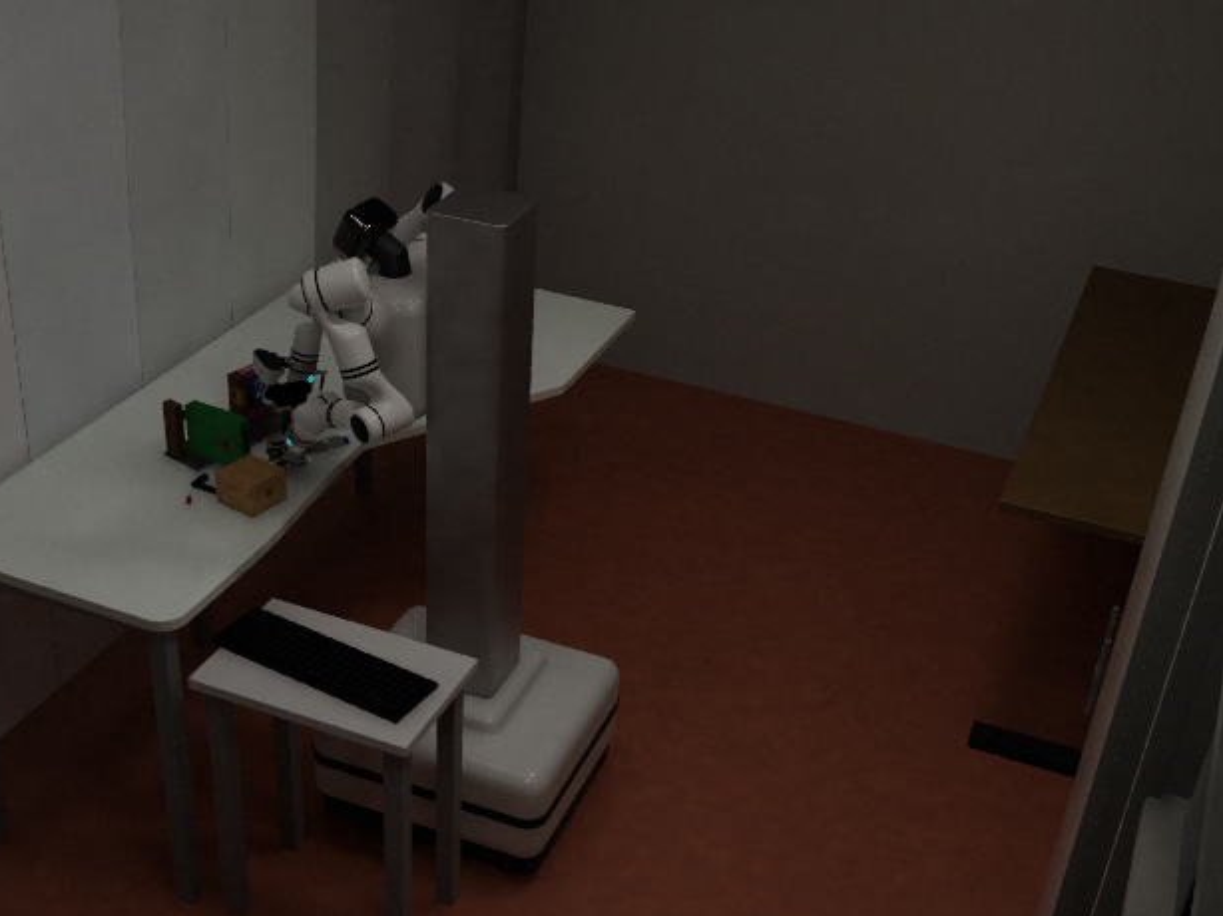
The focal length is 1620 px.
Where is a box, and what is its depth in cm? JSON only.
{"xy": [261, 480], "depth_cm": 326.0}
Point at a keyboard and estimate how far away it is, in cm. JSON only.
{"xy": [393, 699], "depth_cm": 298.2}
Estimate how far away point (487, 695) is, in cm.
347.8
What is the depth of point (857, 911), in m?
3.500
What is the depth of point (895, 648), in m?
4.322
